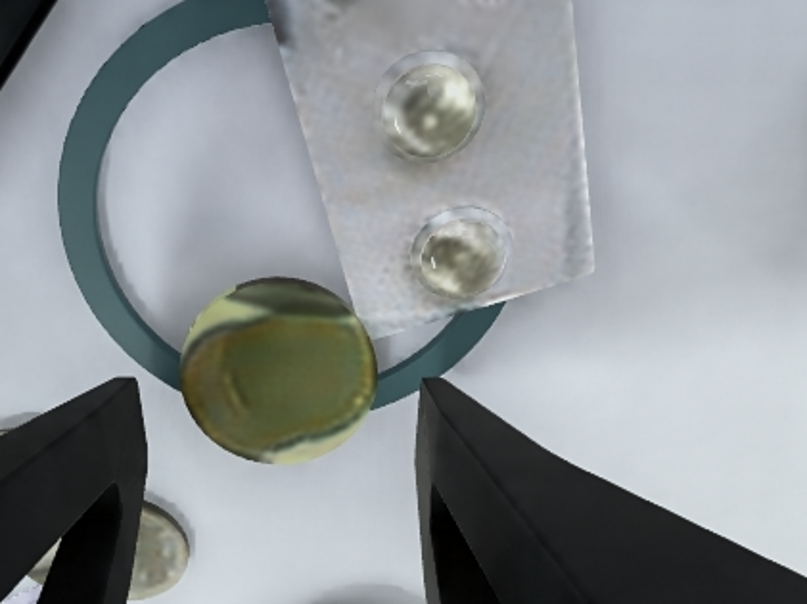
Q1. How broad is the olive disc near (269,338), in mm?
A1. 27mm

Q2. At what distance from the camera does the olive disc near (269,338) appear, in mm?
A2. 107mm

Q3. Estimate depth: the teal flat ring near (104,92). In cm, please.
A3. 9.1cm

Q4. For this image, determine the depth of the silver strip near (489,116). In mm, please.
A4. 91mm

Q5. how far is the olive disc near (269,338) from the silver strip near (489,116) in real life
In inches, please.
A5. 1.6in

